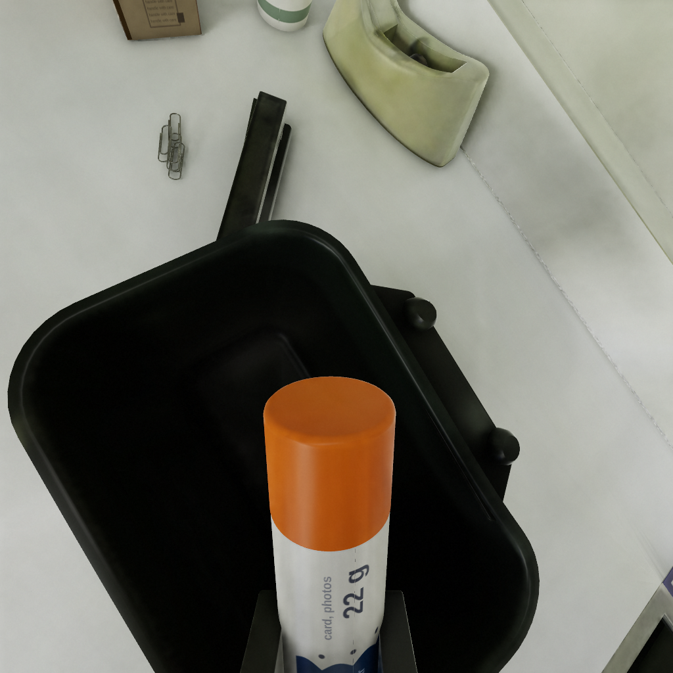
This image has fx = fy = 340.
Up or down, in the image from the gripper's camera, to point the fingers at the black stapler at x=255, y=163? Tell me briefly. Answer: Needs to go up.
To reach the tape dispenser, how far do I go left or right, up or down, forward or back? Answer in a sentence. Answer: Head 4.6 centimetres to the right, 26.9 centimetres up and 28.3 centimetres forward.
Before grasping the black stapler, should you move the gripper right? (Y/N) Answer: N.
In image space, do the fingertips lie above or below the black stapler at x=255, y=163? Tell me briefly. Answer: The fingertips appear below the black stapler at x=255, y=163 in the 2D image.
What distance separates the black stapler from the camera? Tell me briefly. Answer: The depth is 25.7 centimetres.
